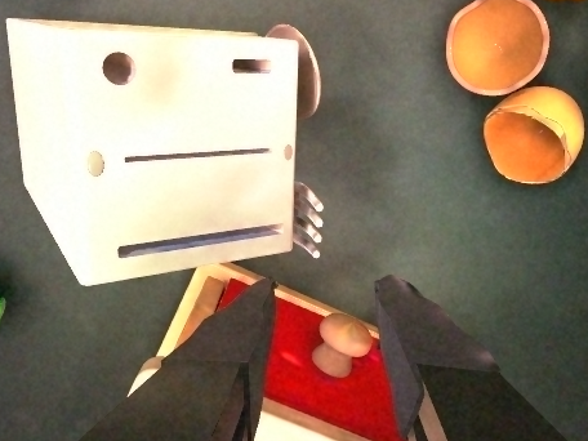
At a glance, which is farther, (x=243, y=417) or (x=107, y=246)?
(x=107, y=246)

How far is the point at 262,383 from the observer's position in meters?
0.11

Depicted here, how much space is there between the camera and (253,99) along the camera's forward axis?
16.8 centimetres

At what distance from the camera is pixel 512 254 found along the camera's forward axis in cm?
29.2

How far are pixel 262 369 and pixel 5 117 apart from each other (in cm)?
23.3

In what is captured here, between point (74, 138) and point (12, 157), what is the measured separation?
6.50 inches

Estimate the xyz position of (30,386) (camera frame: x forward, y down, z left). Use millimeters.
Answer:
(331, 93, 147)

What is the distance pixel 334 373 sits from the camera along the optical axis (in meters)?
0.24

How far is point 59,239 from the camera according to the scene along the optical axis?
0.18 metres

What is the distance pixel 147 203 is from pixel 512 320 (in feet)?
0.73

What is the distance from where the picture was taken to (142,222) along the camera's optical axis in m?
0.16

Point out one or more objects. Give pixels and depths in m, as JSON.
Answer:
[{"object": "white knife block", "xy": [190, 187], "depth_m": 0.167}, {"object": "eggshell", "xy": [552, 119], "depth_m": 0.230}, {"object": "fork", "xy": [310, 210], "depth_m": 0.196}]

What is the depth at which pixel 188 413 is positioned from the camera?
0.08 metres

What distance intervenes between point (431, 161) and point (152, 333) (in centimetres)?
17.6

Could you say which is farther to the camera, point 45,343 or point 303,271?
point 45,343

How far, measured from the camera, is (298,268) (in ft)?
0.99

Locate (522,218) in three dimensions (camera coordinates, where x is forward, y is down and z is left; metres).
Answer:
(0.286, -0.001, -0.119)

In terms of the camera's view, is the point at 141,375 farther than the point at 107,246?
Yes
